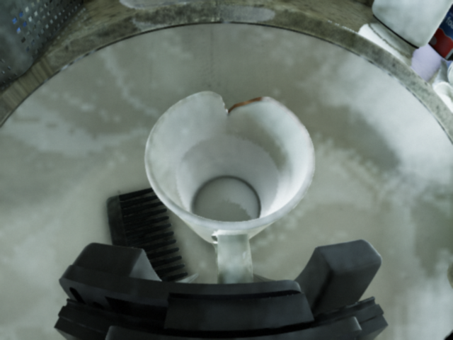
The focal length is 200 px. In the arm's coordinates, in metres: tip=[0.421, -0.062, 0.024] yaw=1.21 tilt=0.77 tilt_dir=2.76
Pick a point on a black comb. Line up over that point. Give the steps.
Black comb: at (116, 219)
Where the gripper would land: (223, 275)
Offset right in the image ≈ -0.103 m
Offset up in the image ≈ 0.046 m
Image right, in the arm's axes = (cos(yaw), sin(yaw)) = (cos(1.21), sin(1.21)) = (0.353, 0.936)
Image up, in the arm's axes = (-sin(yaw), cos(yaw)) = (-0.936, 0.353)
Move = offset right × image right + offset up × image up = -0.103 × (0.353, 0.936) + 0.046 × (-0.936, 0.353) = (-0.079, -0.080) m
Goal = tip + move = (0.421, -0.062) + (-0.079, -0.080) = (0.342, -0.142) m
Length of the move = √((-0.079)² + (-0.080)²) = 0.112 m
Already lined up (within 0.02 m)? 0.112 ≥ 0.02, so no
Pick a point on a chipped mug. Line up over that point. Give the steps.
Chipped mug: at (206, 168)
Where the gripper would land: (223, 275)
Offset right in the image ≈ -0.016 m
Offset up in the image ≈ 0.097 m
Image right, in the arm's axes = (cos(yaw), sin(yaw)) = (cos(1.21), sin(1.21)) = (0.353, 0.936)
Image up, in the arm's axes = (-sin(yaw), cos(yaw)) = (-0.936, 0.353)
Move = offset right × image right + offset up × image up = -0.016 × (0.353, 0.936) + 0.097 × (-0.936, 0.353) = (-0.096, 0.019) m
Goal = tip + move = (0.421, -0.062) + (-0.096, 0.019) = (0.325, -0.043) m
Length of the move = √((-0.096)² + 0.019²) = 0.098 m
Already lined up (within 0.02 m)? 0.098 ≥ 0.02, so no
